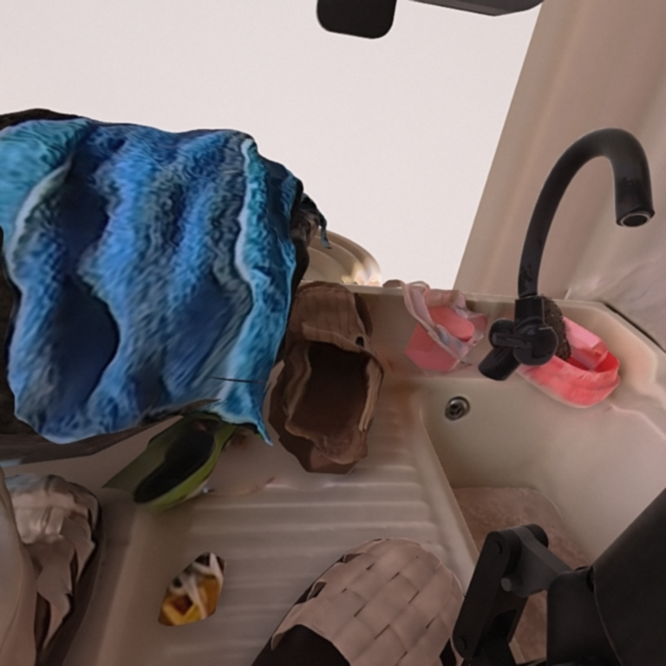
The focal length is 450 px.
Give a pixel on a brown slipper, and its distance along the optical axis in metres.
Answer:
[324, 376], 0.407 metres

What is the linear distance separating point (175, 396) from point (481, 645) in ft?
0.66

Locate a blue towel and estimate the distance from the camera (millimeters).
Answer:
[186, 297], 234 millimeters

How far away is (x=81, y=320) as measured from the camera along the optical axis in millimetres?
221

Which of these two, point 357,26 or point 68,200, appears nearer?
point 357,26

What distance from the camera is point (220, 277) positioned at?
0.778ft

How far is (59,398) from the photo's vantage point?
0.23 meters

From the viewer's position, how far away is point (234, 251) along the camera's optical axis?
23.4cm

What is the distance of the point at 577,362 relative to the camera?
566mm

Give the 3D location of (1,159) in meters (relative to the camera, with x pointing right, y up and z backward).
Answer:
(-0.155, 0.081, -0.211)

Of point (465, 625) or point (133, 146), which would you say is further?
point (133, 146)

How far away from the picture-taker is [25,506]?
266mm

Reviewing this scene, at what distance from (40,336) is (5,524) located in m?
0.09

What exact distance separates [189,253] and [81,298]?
0.06m

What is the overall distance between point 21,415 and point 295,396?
195 mm

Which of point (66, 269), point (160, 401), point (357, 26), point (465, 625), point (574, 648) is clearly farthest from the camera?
point (160, 401)

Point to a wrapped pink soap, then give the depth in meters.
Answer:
(428, 349), 0.539 meters

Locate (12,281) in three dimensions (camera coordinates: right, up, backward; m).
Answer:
(-0.146, 0.024, -0.205)

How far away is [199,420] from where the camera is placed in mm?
387

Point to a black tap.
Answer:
(639, 179)

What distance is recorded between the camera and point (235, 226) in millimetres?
232
